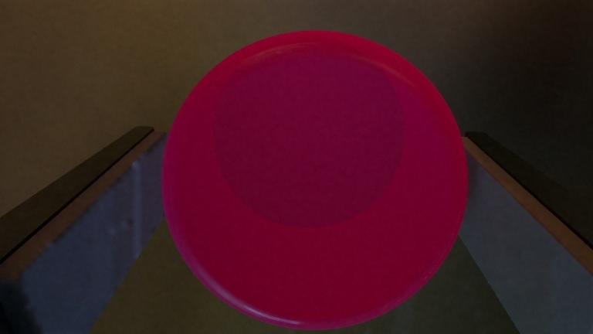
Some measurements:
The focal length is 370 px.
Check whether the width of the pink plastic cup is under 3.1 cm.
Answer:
No
